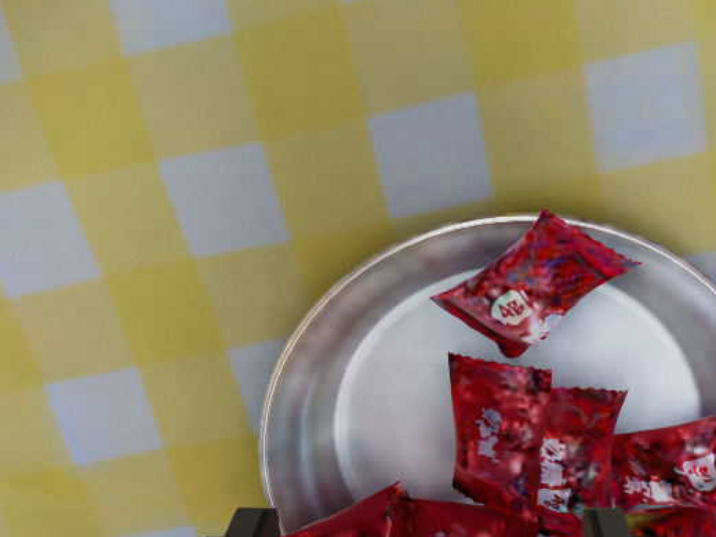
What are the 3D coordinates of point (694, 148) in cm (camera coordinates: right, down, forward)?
(8.5, -3.0, 18.9)

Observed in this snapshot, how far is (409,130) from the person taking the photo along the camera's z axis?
197 millimetres

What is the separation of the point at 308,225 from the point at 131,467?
92 mm

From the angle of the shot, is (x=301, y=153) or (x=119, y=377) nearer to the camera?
(x=301, y=153)

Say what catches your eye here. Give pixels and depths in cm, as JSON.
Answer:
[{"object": "red wrapped candy", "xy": [487, 432], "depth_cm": 20.7}]

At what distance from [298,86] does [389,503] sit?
117 millimetres

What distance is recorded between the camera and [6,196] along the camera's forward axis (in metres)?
0.22

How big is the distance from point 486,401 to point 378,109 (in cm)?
8.1

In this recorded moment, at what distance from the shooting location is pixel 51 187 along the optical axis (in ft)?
0.71

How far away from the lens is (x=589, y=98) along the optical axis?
18.8 cm

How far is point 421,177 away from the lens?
0.20 metres

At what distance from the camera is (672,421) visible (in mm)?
212

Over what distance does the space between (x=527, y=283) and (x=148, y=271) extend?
101 mm

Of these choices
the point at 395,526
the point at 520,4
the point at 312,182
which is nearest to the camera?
the point at 520,4

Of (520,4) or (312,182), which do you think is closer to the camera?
(520,4)

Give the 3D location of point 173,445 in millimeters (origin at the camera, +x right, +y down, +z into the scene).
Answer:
(-52, 50, 238)

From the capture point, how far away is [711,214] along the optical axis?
0.19m

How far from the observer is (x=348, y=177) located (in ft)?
0.67
